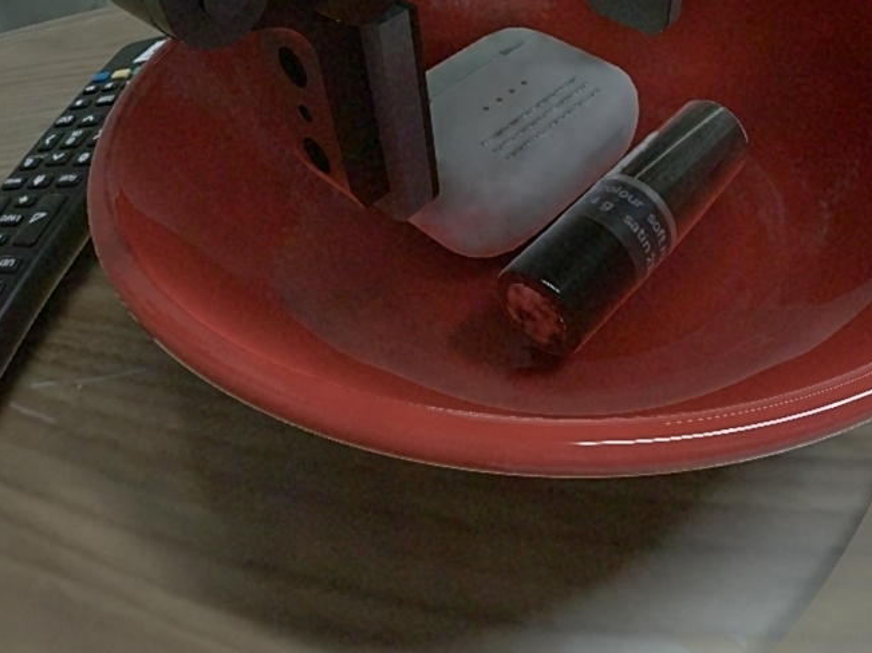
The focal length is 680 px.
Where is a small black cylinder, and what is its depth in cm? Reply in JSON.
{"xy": [619, 217], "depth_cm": 10.8}
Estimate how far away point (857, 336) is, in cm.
8.2
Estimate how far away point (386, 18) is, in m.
0.08
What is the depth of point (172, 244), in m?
0.10
